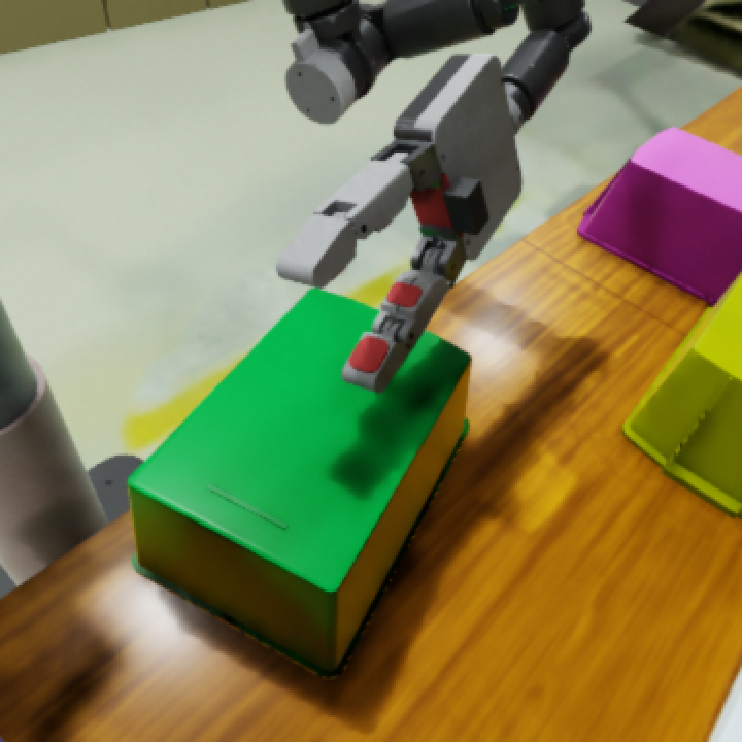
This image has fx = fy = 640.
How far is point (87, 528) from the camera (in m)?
0.954
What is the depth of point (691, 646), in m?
0.606
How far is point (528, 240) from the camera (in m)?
1.019
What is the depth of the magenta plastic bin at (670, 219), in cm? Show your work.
Real size ≈ 23.7 cm
Edge pixels: (673, 286), (739, 154)
Apparent size = √((739 - 673)² + (286 - 154)²) = 148 px
Depth = focal length × real size / apparent size = 640 × 23.7 / 148 = 102.5 cm
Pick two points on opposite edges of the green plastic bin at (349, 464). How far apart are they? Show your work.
Real size ≈ 24.3 cm
Edge pixels: (193, 409), (418, 526)
Apparent size = √((418 - 193)² + (526 - 409)²) = 254 px
